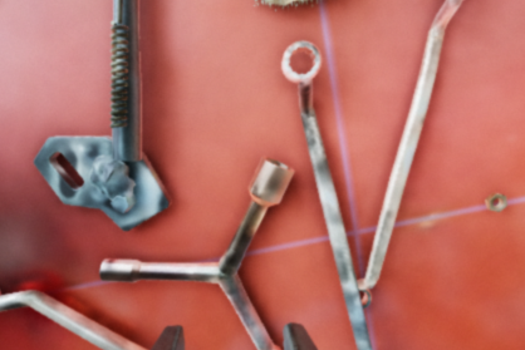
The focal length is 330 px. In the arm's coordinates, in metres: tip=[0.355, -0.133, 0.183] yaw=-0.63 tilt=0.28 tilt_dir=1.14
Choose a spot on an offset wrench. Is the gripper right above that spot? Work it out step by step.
Offset wrench: pixel (340, 259)
Going straight down, the gripper lands at: (243, 222)
Error right in the picture: about 0.060 m
Error up in the picture: about -0.021 m
Picture right, in the arm's axes = (cos(yaw), sin(yaw)) = (cos(-0.63), sin(-0.63)) = (0.808, -0.589)
Picture up, in the arm's axes = (-sin(yaw), cos(yaw)) = (0.589, 0.808)
Move = error right * picture right + error up * picture up = 0.060 * (0.808, -0.589) + (-0.021) * (0.589, 0.808) = (0.036, -0.052) m
New position = tip + move = (0.355, -0.133) + (0.036, -0.052) = (0.391, -0.185) m
Length of the move = sqrt(0.036^2 + (-0.052)^2) = 0.063 m
Lined up (within 0.02 m)? 0.063 >= 0.02, so no
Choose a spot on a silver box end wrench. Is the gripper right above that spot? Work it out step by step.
Silver box end wrench: pixel (382, 236)
Going straight down, the gripper lands at: (243, 222)
Error right in the picture: about 0.083 m
Error up in the picture: about -0.005 m
Picture right, in the arm's axes = (cos(yaw), sin(yaw)) = (cos(-0.63), sin(-0.63)) = (0.808, -0.589)
Picture up, in the arm's axes = (-sin(yaw), cos(yaw)) = (0.589, 0.808)
Move = error right * picture right + error up * picture up = 0.083 * (0.808, -0.589) + (-0.005) * (0.589, 0.808) = (0.064, -0.053) m
New position = tip + move = (0.355, -0.133) + (0.064, -0.053) = (0.419, -0.186) m
Length of the move = sqrt(0.064^2 + (-0.053)^2) = 0.083 m
Lined up (within 0.02 m)? 0.083 >= 0.02, so no
